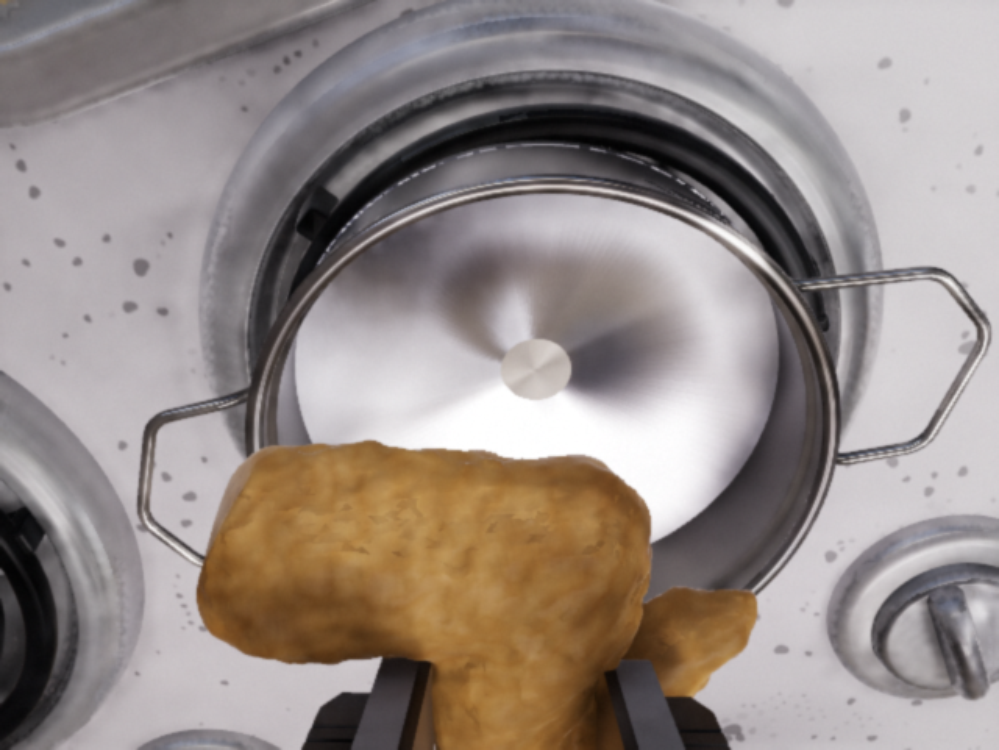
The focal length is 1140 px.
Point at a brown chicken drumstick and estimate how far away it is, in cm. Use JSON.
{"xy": [414, 580], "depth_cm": 13.3}
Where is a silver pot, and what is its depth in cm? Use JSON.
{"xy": [629, 272], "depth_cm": 19.9}
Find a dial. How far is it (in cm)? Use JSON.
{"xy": [921, 649], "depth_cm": 26.1}
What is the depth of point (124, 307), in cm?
22.5
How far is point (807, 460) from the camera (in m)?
0.192
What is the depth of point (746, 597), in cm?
15.6
